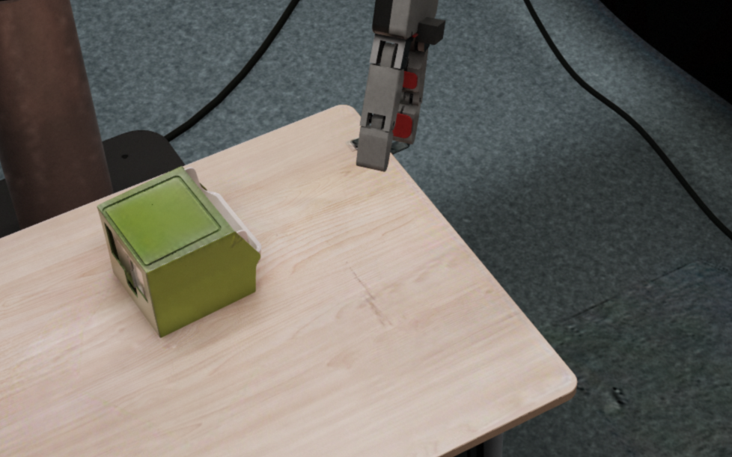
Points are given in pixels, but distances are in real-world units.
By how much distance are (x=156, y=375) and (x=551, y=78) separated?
1512mm

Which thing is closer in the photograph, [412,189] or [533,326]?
[533,326]

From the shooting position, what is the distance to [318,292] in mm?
1906

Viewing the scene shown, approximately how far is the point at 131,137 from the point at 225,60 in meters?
0.573

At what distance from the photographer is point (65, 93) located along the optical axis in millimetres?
2115

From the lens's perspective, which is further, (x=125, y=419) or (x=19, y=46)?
(x=19, y=46)

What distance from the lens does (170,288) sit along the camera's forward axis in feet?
5.946

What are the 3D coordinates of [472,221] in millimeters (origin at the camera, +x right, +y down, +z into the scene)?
(205, -14, 2824)

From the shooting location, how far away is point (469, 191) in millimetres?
2878

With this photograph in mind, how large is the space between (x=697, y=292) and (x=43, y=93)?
1.254 m

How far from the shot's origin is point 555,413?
2510 mm

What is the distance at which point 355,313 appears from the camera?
6.166 ft

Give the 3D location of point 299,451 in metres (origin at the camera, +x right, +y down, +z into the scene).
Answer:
(-0.079, 0.263, 1.738)

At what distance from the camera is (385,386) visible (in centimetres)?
179.9

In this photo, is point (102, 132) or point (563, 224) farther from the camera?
point (102, 132)

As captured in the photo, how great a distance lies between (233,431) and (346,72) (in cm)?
149.2

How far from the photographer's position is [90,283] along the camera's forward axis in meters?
1.930
